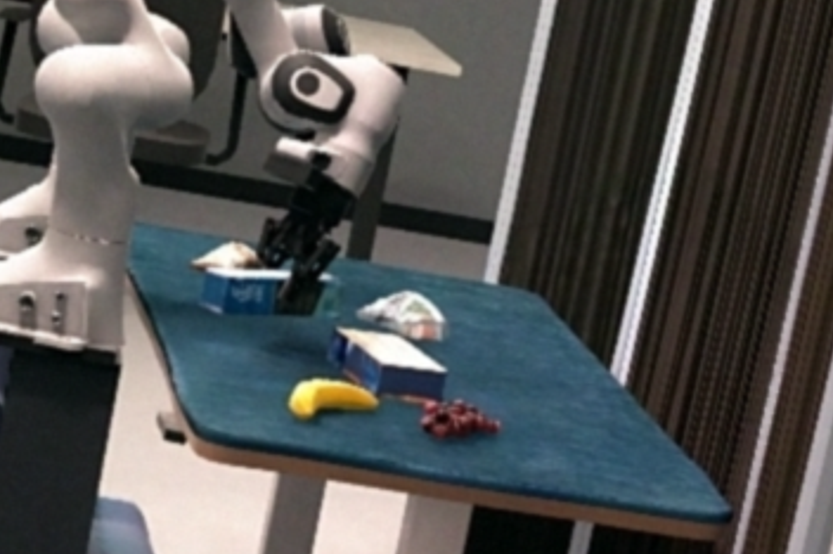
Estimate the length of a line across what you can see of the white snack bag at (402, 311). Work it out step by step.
True size ≈ 11.9 cm
Edge pixels: (376, 301), (446, 328)
Size in pixels = sqrt((446 - 376)^2 + (328 - 301)^2) = 75 px
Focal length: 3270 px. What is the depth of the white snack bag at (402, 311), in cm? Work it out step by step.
Depth = focal length * true size / size in pixels = 3270 * 11.9 / 75 = 518.8 cm
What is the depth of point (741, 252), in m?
4.801
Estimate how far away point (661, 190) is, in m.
5.018
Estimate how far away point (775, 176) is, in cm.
473.9
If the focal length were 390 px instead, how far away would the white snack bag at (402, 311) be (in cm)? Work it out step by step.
Depth = focal length * true size / size in pixels = 390 * 11.9 / 75 = 61.9 cm
